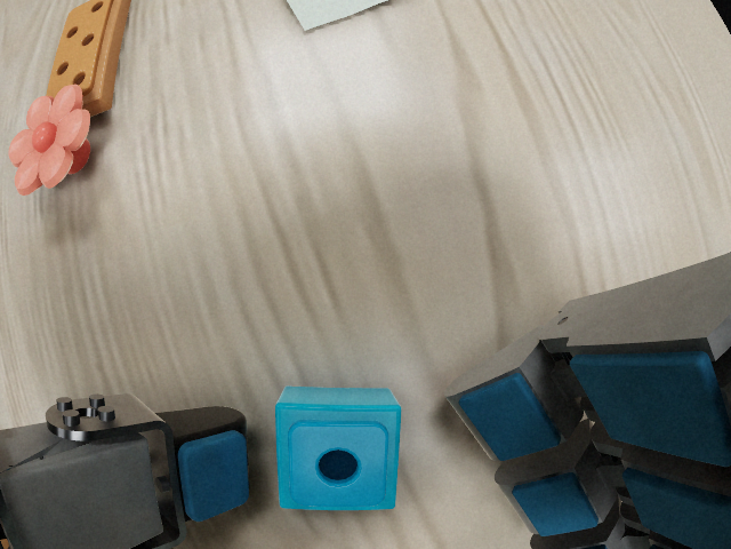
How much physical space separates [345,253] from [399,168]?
0.032 meters

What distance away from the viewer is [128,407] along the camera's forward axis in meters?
0.063

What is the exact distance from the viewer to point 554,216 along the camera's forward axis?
0.113 metres

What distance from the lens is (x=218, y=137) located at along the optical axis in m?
0.104

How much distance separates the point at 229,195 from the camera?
10.4cm

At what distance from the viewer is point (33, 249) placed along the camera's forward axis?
95mm

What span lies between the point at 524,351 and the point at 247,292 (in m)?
0.078

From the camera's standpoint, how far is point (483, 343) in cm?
10.9

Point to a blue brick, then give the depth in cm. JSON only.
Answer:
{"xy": [344, 460], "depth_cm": 8.3}

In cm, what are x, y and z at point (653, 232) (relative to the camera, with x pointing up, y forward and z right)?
(1.8, 11.8, 12.4)

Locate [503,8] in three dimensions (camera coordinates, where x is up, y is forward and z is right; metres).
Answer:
(0.116, 0.118, 0.060)

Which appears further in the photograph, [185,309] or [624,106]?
[624,106]

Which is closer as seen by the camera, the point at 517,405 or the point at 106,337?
the point at 517,405

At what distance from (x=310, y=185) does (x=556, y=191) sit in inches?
3.40

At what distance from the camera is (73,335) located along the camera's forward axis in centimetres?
9.6

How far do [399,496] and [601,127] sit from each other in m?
0.162

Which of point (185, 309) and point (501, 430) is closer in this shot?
point (501, 430)

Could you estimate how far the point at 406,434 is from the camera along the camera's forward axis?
105 mm
